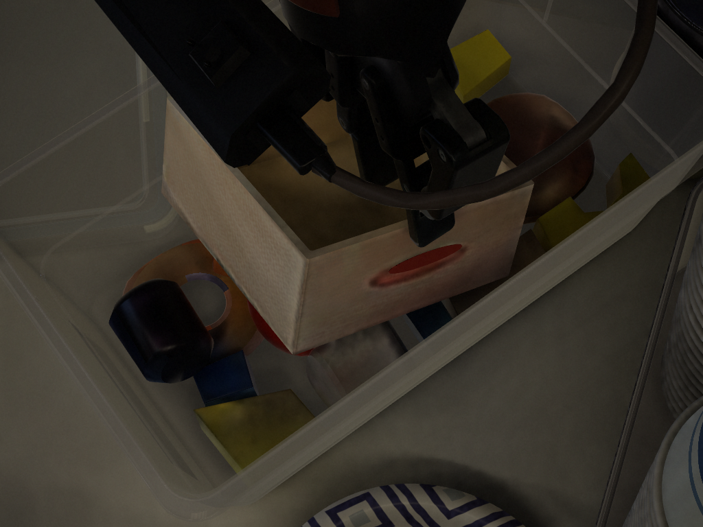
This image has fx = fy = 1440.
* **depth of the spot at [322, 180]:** 77 centimetres.
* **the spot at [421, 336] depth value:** 73 centimetres.
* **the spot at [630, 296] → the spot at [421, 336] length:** 12 centimetres.
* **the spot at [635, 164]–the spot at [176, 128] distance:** 24 centimetres.
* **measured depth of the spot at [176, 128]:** 71 centimetres.
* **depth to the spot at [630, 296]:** 77 centimetres.
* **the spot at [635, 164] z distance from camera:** 77 centimetres.
